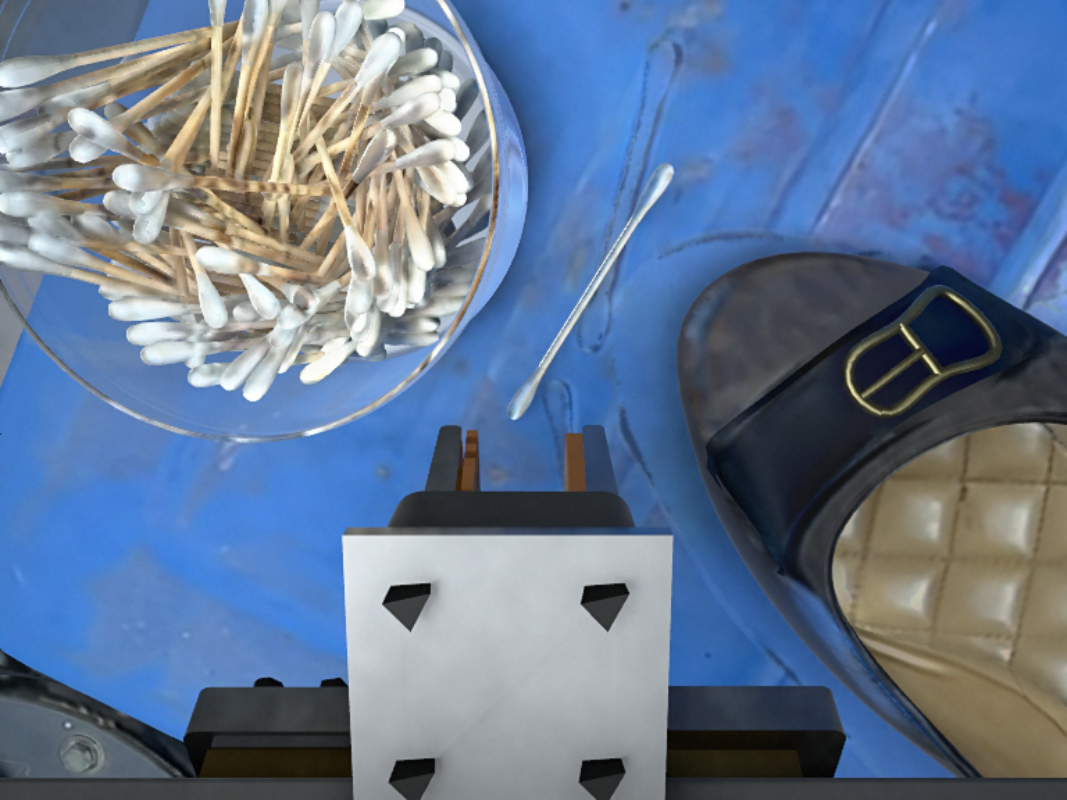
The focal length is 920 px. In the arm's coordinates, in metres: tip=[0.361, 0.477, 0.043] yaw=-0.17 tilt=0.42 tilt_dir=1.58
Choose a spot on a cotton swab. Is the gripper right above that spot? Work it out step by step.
Cotton swab: at (649, 192)
Going straight down, the gripper lands at: (542, 398)
Gap right in the picture ~ 0.025 m
Gap up in the picture ~ 0.050 m
Picture right, in the arm's axes = (cos(yaw), sin(yaw)) = (cos(-0.17), sin(-0.17)) = (0.986, -0.169)
Picture up, in the arm's axes = (-sin(yaw), cos(yaw)) = (0.169, 0.986)
Move = gap right * picture right + gap up * picture up = 0.025 * (0.986, -0.169) + 0.050 * (0.169, 0.986) = (0.033, 0.045) m
Goal = tip + move = (0.361, 0.477) + (0.033, 0.045) = (0.394, 0.522) m
Distance to move = sqrt(0.033**2 + 0.045**2) = 0.056 m
Lined up (within 0.02 m)? 0.056 >= 0.02, so no
